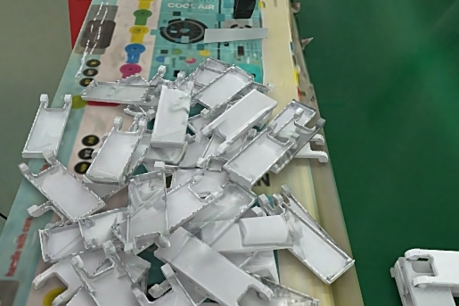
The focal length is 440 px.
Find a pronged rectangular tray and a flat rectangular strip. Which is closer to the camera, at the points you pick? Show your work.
Pronged rectangular tray: at (121, 153), depth ≈ 48.4 cm
Flat rectangular strip: at (218, 33), depth ≈ 70.1 cm
Depths: 48.4 < 70.1
Closer: pronged rectangular tray
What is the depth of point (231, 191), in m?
0.463
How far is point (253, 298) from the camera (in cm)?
39.3
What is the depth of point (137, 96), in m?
0.566
